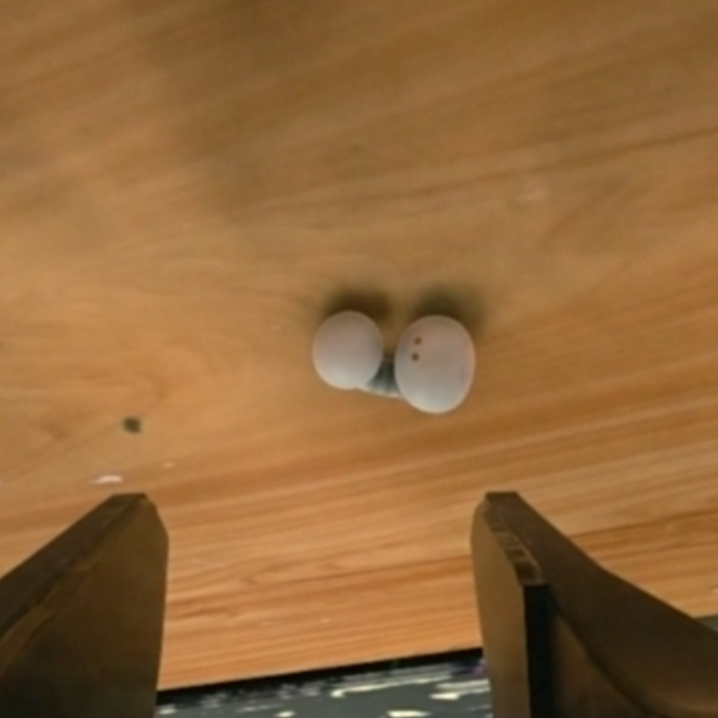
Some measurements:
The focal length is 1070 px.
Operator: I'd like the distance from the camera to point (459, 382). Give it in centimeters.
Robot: approx. 17.6 centimeters
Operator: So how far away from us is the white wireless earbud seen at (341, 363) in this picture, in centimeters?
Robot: approx. 17.6 centimeters
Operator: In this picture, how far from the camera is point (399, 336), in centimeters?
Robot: approx. 18.9 centimeters
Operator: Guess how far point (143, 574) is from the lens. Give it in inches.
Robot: approx. 5.3 inches
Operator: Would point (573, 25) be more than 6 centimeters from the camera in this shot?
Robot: yep
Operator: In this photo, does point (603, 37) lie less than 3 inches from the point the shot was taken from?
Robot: nope
